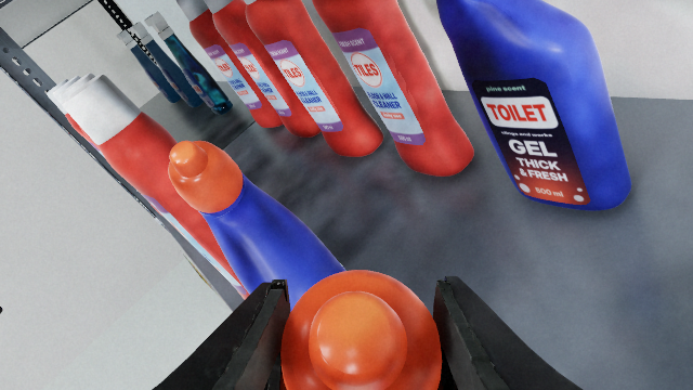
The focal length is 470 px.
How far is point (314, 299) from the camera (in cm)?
8.2
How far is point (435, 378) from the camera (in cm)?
8.1
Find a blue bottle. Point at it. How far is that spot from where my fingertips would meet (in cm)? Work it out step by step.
Where the fingertips would meet: at (360, 303), depth ≈ 9.7 cm
Blue bottle: at (560, 94), depth ≈ 29.0 cm
Ahead = object depth − fingertip depth = 29.0 − 9.7 = 19.3 cm
Right of the fingertips ≈ 12.8 cm
Down from the fingertips ≈ -8.3 cm
Total distance = √(ahead² + right² + down²) = √(19.3² + 12.8² + (-8.3)²) = 24.6 cm
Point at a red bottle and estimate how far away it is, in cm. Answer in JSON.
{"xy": [394, 96], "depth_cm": 42.9}
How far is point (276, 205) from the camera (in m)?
0.257
